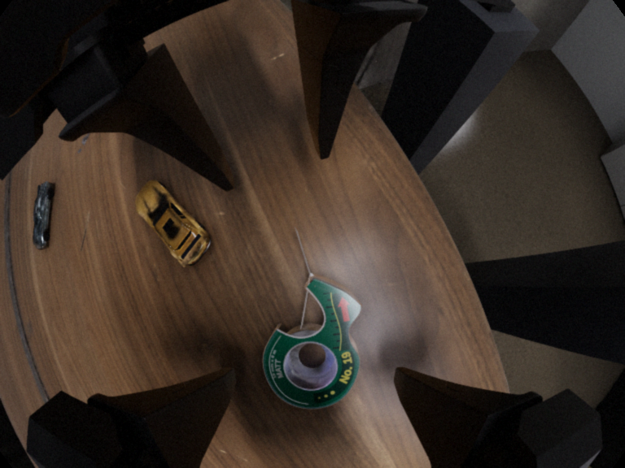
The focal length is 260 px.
| the green tape dispenser located at (x=329, y=374) vs pixel (x=46, y=279) farther | Pixel (x=46, y=279). |
| closer to camera (the yellow toy car located at (x=194, y=236) vs pixel (x=150, y=439)) | Pixel (x=150, y=439). |
| the dark grey toy car located at (x=42, y=213) depth (from camera) | 17 cm. |
| pixel (x=452, y=463) camera range | 6 cm. |
| depth reading for pixel (x=216, y=465) | 14 cm. |
